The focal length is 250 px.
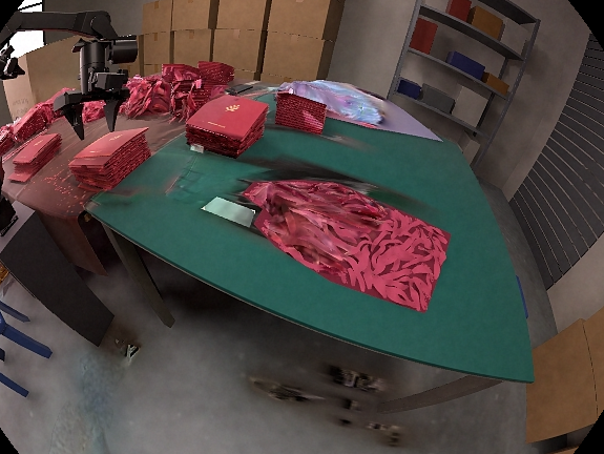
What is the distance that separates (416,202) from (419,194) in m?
0.04

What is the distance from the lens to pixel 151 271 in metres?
0.84

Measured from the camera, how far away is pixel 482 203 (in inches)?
24.38

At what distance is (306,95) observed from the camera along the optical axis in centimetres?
77.0

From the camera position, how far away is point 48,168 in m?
0.41

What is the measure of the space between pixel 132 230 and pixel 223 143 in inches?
10.30

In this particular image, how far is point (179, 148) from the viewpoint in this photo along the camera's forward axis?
510mm

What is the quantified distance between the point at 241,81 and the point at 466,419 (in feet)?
6.11

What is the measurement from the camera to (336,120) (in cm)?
80.6

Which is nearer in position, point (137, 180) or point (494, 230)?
point (137, 180)

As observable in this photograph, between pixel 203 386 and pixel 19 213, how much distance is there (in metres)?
0.70

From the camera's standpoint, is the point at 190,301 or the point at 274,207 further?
the point at 190,301

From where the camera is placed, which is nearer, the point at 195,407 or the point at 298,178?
the point at 298,178

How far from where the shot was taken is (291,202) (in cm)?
41.5

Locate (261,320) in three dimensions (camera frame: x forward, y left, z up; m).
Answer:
(0.809, 0.143, -0.326)

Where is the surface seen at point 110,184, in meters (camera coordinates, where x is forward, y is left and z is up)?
(0.374, 0.374, 0.085)

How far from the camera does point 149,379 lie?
0.56m

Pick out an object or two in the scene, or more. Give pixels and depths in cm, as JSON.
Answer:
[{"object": "stool", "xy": [46, 352], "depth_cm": 44.6}]
